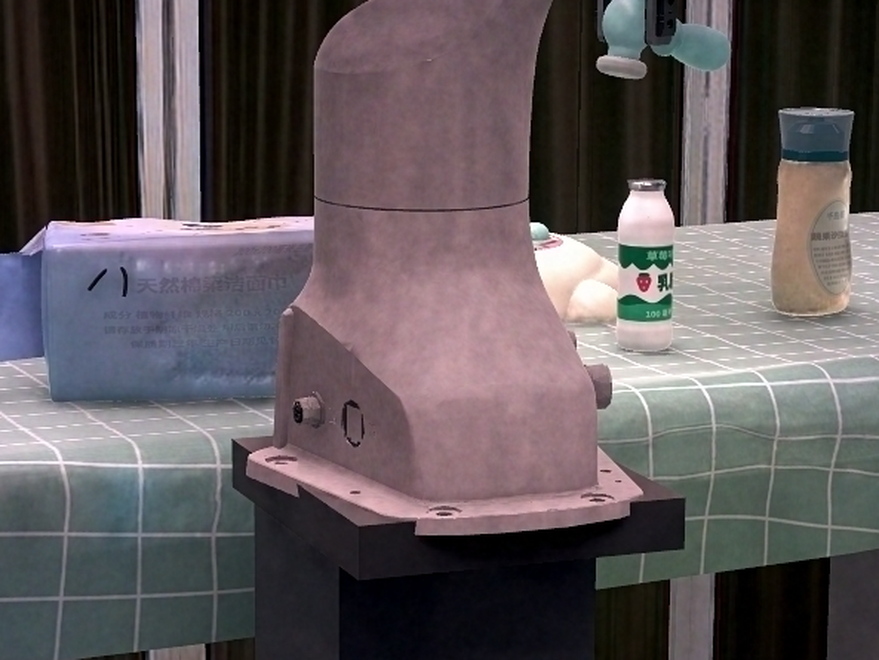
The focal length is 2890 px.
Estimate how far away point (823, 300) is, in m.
2.07
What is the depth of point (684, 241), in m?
2.43
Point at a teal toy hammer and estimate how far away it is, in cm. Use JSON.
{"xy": [615, 31], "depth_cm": 197.6}
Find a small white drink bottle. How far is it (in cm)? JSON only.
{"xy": [635, 276], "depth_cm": 192.0}
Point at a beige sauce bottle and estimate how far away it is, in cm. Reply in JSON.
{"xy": [799, 245], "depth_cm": 206.4}
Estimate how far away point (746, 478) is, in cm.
182.2
